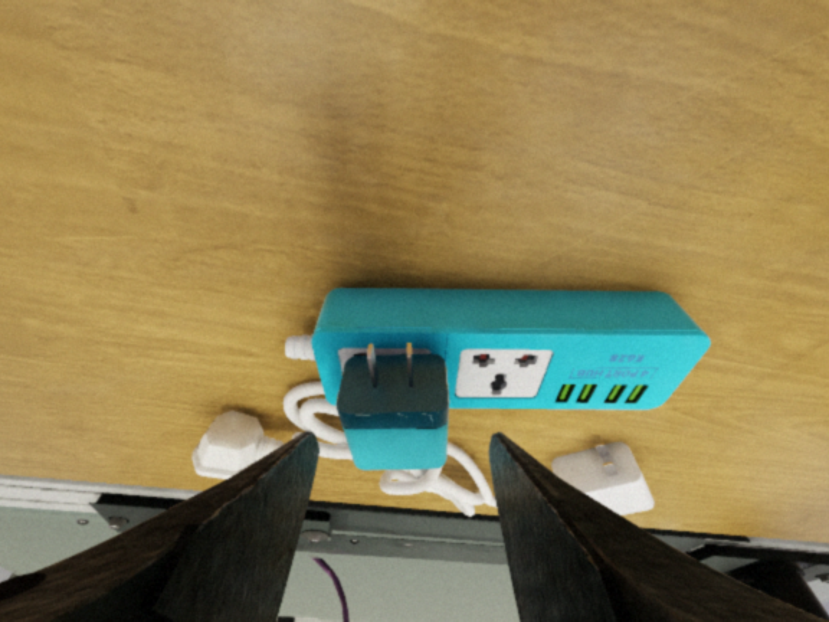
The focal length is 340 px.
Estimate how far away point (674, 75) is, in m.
0.10
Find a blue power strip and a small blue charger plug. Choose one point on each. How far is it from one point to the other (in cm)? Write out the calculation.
Blue power strip: pixel (586, 367), depth ≈ 14.1 cm
Small blue charger plug: pixel (370, 408), depth ≈ 11.3 cm
Difference in the image plane ≈ 8.5 cm
Depth difference = 14.1 - 11.3 = 2.8 cm
Total distance = sqrt(difference in the image plane^2 + depth difference^2) = sqrt(8.5^2 + 2.8^2) = 8.9 cm
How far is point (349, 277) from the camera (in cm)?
14.9
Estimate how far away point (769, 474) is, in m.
0.27
